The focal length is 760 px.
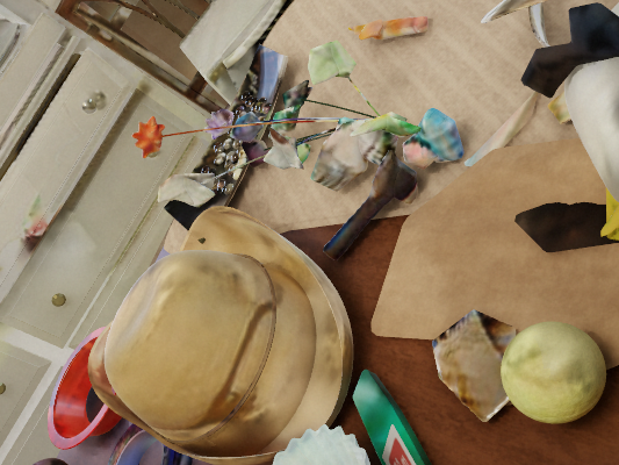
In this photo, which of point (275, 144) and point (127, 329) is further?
point (275, 144)

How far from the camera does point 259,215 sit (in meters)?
0.878

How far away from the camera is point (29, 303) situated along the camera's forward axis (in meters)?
1.896

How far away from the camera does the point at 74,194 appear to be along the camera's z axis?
189.4cm

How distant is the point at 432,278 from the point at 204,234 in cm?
33.0

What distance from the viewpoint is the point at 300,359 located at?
0.688 metres

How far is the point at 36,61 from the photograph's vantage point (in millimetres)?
1756

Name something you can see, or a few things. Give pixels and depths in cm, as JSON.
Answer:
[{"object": "wide-brimmed hat", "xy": [189, 366], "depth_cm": 64.2}, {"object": "pale yellow-green ball", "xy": [568, 358], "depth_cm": 46.6}]

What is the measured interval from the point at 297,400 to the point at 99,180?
1359mm

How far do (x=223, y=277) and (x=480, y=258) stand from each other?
0.228 m

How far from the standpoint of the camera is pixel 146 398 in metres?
0.659

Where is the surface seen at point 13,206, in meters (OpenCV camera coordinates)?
(-0.679, -0.060, 1.769)

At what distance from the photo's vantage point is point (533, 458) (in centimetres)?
51.0

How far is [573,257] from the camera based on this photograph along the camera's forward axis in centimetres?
55.3

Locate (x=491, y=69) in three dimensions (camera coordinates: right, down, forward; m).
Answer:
(0.171, -0.153, 0.715)

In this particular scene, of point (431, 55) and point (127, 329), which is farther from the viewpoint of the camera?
point (431, 55)

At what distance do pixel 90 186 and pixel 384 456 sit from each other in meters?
1.482
